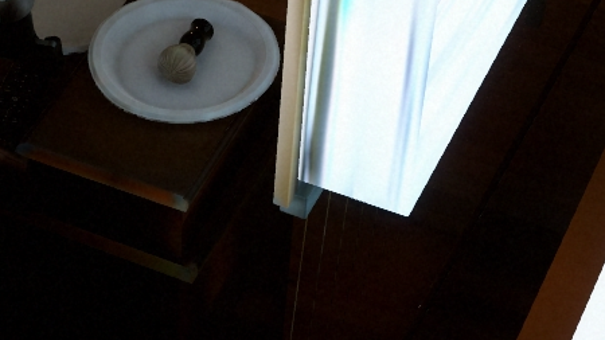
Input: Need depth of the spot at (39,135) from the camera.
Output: 2.49 metres
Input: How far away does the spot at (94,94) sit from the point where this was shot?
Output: 2.55 metres
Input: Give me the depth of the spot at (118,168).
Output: 2.45 metres
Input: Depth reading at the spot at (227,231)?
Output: 2.69 metres
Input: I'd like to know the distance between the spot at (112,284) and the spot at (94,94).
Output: 0.27 metres
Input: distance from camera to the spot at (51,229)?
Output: 2.56 metres
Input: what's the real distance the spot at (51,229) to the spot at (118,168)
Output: 0.17 metres
